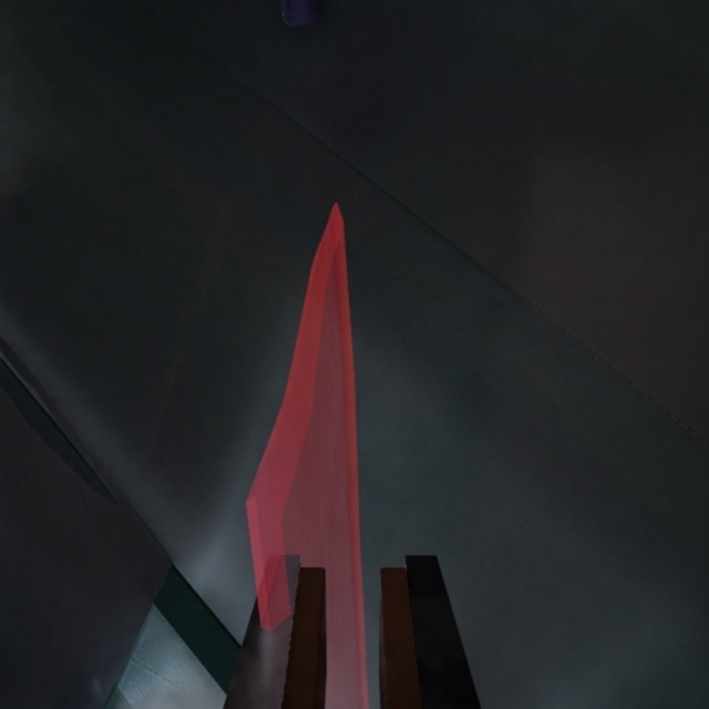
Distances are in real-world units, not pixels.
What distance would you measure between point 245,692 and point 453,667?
0.063 feet

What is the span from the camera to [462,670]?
0.237 ft

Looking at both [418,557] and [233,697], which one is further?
[418,557]

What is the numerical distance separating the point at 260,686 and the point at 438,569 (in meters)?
0.026

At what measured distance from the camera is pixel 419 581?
8.7 centimetres

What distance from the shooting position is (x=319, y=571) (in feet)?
0.294

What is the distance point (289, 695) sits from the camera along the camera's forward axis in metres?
0.070

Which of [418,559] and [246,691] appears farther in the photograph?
[418,559]

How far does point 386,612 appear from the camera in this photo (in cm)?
8.2

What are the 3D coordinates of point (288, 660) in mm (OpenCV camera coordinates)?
(-6, 29, 75)

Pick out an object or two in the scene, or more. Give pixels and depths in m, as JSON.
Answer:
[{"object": "red folded sheets", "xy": [325, 505], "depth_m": 0.168}]

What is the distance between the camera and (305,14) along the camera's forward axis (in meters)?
0.267

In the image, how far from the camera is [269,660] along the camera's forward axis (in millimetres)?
74

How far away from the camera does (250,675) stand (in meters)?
0.072

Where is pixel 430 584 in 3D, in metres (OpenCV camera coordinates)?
(0.008, 0.025, 0.086)

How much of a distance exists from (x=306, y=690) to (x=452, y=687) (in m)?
0.013
